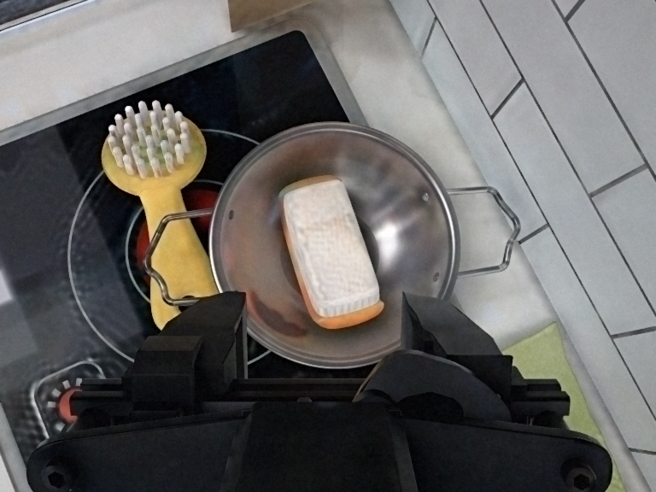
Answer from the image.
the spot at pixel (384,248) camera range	0.305m
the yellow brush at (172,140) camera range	0.290m
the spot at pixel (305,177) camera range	0.303m
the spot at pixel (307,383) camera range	0.145m
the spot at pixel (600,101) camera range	0.218m
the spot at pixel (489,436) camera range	0.121m
